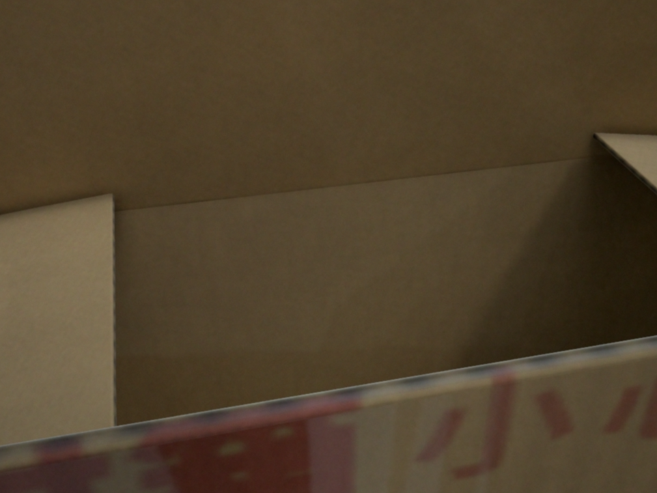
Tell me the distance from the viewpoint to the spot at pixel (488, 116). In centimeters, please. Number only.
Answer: 31.4
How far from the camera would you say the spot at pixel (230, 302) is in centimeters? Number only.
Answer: 35.0
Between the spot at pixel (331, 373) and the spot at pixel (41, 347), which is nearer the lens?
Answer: spot at pixel (41, 347)
